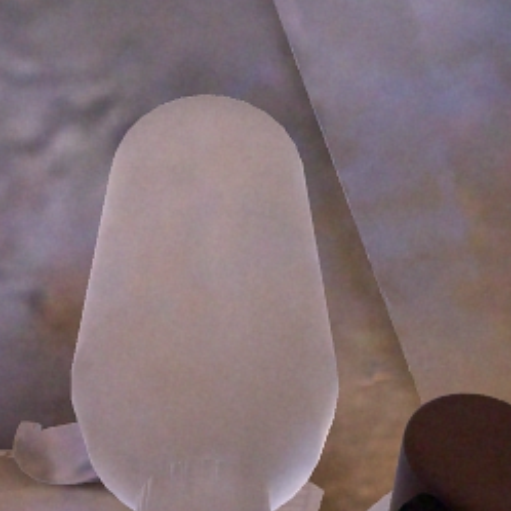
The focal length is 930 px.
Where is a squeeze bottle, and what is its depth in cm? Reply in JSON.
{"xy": [243, 308], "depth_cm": 11.6}
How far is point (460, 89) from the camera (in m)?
0.165
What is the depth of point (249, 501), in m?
0.104
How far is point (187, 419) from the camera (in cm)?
10.9
